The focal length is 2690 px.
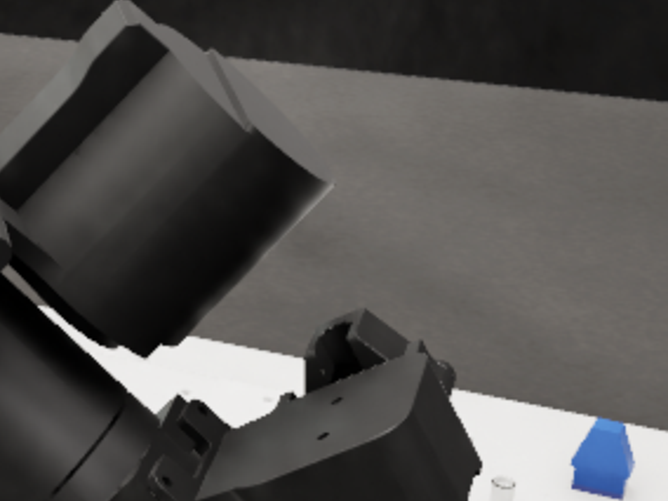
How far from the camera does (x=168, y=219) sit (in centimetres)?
61.8

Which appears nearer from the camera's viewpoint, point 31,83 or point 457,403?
point 457,403

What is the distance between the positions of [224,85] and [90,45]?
1.36 inches

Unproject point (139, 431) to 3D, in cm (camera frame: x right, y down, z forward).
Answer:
(-4.7, 4.4, 64.6)

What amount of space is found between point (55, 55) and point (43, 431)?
2.496 ft

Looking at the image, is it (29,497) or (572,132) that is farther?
(572,132)

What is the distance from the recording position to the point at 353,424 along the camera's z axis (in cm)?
63.0

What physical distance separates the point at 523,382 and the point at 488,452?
85 mm

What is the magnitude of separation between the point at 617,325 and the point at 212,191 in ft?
1.750

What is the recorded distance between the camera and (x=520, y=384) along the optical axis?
1.065 m

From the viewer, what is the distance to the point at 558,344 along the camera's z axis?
110.5 cm

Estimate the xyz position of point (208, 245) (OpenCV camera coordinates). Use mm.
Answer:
(-29, -1, 623)

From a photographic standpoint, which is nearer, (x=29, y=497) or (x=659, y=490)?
(x=29, y=497)

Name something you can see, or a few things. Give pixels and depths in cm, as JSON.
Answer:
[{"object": "blue angular peg", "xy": [612, 452], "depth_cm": 95.6}]

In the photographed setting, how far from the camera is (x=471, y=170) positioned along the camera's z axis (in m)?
1.282

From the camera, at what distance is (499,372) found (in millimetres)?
1073

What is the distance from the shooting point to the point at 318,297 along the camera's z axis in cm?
112.5

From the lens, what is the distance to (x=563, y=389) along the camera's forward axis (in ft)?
3.494
